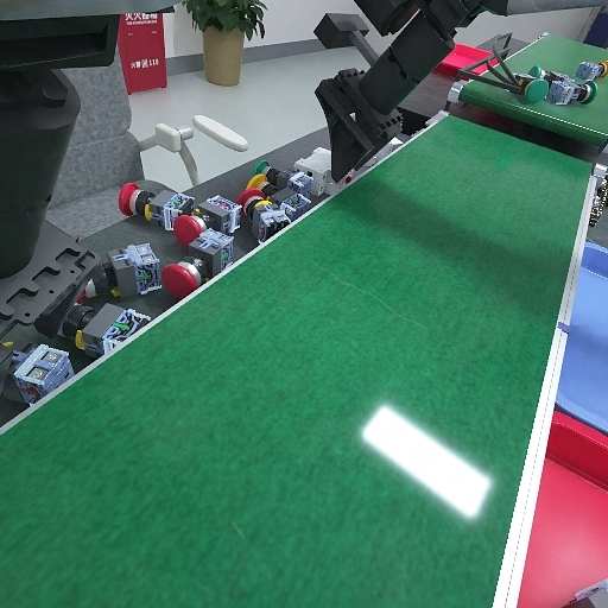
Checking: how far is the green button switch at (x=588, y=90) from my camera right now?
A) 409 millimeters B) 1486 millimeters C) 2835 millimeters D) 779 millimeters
D

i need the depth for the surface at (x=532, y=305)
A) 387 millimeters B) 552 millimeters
A

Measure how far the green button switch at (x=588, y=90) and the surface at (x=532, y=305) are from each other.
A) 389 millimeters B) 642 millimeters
B

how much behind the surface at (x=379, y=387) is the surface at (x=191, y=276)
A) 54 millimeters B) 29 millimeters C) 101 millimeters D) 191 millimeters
C

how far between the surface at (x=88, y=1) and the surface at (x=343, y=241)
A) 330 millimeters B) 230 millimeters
A

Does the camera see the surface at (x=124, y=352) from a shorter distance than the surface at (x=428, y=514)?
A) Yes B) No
B

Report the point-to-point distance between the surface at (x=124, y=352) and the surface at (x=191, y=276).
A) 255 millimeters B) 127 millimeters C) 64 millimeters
B

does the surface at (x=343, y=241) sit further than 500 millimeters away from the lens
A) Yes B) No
B

